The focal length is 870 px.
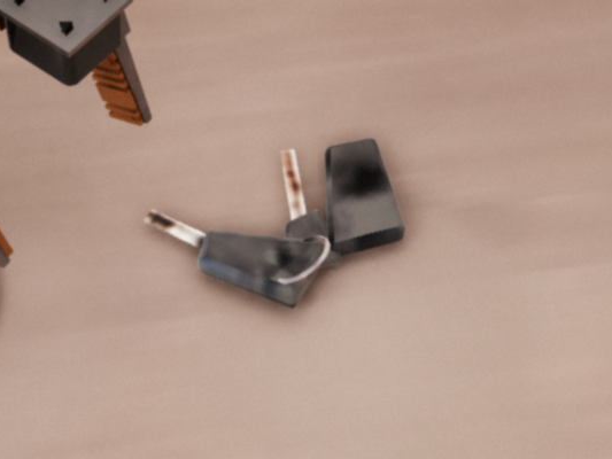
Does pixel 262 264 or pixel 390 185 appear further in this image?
pixel 390 185

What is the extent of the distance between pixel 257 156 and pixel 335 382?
121mm

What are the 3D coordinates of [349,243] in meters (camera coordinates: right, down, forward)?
(0.019, 0.006, 0.372)

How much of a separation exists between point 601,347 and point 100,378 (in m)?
0.203

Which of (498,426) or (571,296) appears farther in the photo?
(571,296)

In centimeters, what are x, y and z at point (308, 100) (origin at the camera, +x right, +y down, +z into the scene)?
(0.1, -6.4, 43.1)

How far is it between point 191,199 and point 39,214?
70 mm

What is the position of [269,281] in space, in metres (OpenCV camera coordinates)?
(-0.015, 0.022, 0.358)

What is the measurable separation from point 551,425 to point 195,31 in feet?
0.880

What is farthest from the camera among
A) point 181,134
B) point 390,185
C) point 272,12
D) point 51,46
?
point 272,12

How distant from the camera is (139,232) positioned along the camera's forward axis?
391mm

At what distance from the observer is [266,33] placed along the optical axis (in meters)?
0.458

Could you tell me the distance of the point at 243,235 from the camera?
0.375 metres

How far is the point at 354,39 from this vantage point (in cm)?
45.3

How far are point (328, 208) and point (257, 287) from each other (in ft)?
0.163

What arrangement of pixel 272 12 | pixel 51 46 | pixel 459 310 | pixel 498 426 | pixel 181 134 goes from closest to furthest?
pixel 51 46 → pixel 498 426 → pixel 459 310 → pixel 181 134 → pixel 272 12

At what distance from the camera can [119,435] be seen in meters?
0.338

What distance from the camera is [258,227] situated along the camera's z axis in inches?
15.35

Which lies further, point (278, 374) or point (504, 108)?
point (504, 108)

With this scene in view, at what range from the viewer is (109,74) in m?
0.313

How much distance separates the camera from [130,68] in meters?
0.315

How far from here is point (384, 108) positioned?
1.398 feet

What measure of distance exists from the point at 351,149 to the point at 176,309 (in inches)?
4.26
